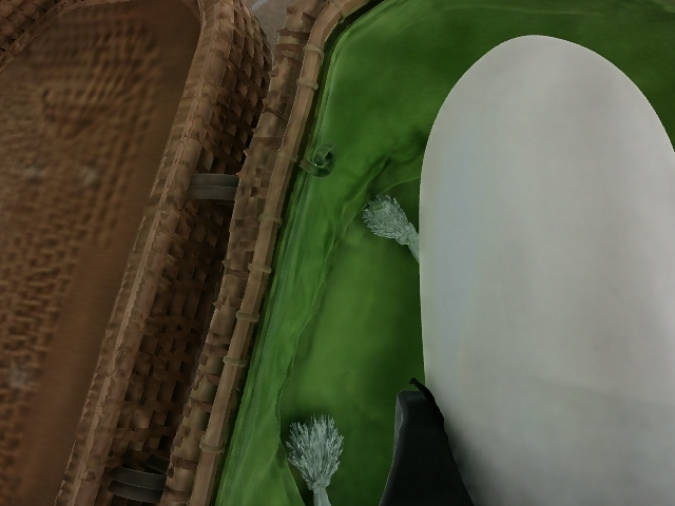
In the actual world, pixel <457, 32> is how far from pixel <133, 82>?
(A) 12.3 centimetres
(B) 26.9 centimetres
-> A
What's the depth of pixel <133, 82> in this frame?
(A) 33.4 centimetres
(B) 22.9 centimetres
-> B
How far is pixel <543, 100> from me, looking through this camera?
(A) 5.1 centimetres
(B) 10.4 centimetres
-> B
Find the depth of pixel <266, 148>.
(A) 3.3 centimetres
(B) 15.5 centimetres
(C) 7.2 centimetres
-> B
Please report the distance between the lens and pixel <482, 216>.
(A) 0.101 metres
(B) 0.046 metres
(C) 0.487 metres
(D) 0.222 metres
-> A
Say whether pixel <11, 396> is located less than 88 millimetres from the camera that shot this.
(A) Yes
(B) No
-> B
